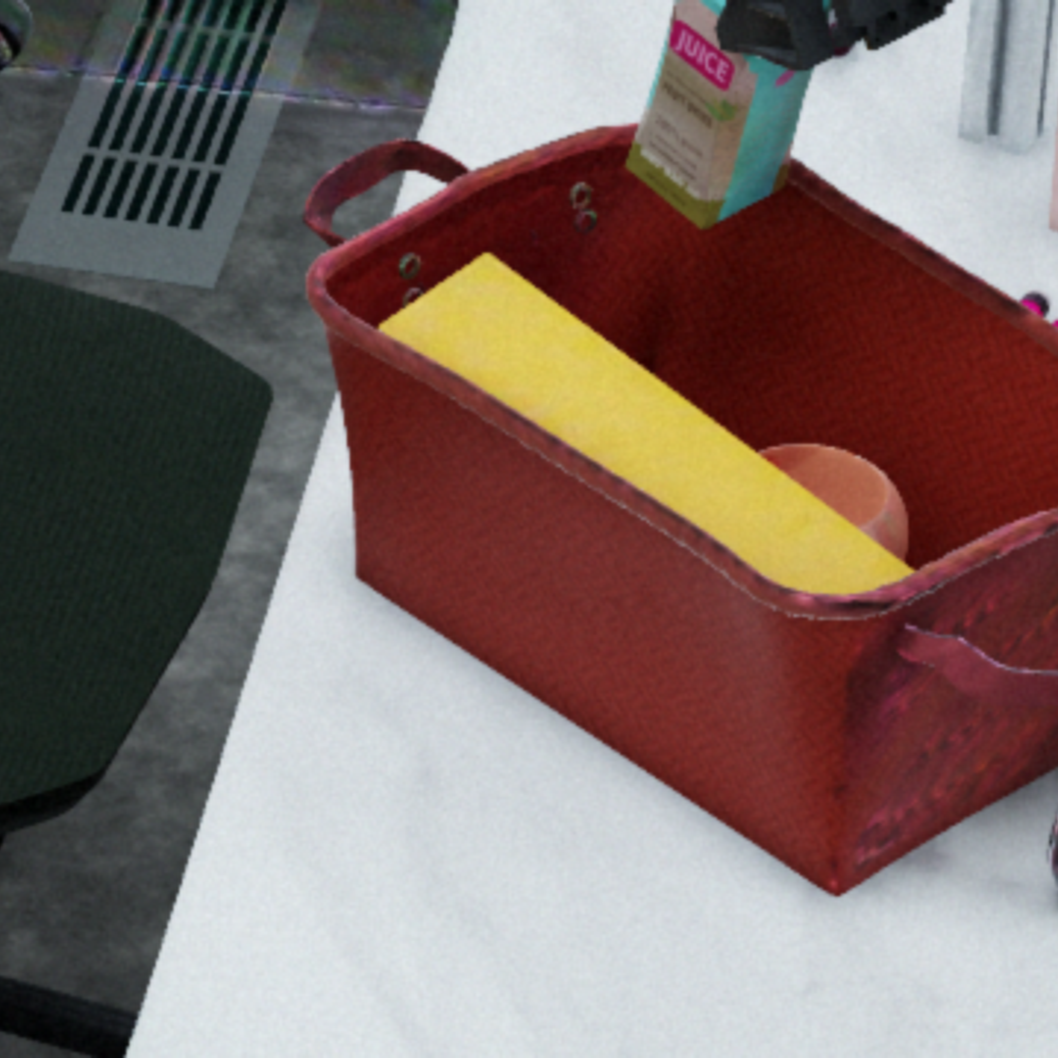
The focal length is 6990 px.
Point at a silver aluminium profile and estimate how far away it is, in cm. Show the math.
Position in the image: (1018, 33)
Endpoints: (964, 70), (1054, 79)
Apparent span = √((1054 − 964)² + (79 − 70)²) = 90 px
True span ≈ 4.9 cm
Distance from the camera = focal length × true span ÷ apparent span = 6990 × 4.9 ÷ 90 = 380.6 cm
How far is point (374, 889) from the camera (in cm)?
311.1
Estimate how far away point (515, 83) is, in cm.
367.3
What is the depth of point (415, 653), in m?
3.256
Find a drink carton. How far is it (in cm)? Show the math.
Position in the image: (703, 166)
Endpoints: (649, 95), (793, 138)
Apparent span = √((793 − 649)² + (138 − 95)²) = 150 px
True span ≈ 7.1 cm
Distance from the camera = focal length × true span ÷ apparent span = 6990 × 7.1 ÷ 150 = 330.9 cm
